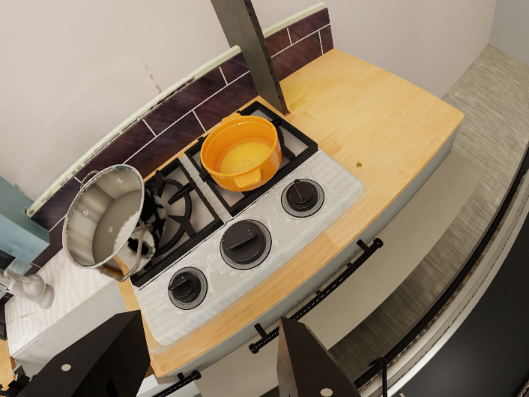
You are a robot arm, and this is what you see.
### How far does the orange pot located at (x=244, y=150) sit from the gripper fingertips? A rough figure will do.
Around 28 cm, I'd say.

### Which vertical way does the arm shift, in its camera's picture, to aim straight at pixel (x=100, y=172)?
Direction: up.

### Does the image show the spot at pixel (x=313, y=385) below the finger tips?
Yes.

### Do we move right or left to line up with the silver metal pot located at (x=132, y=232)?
Looks like left.

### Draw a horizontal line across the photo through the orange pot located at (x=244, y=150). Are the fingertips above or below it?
The fingertips appear below the orange pot located at (x=244, y=150) in the photo.

